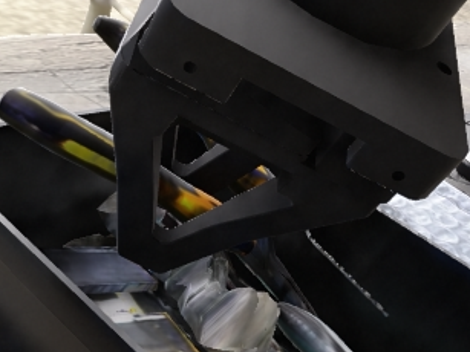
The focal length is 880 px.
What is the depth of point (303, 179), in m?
0.193
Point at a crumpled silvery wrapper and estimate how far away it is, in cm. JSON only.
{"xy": [238, 334], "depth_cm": 24.0}
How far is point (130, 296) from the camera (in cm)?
26.1
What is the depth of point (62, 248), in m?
0.265
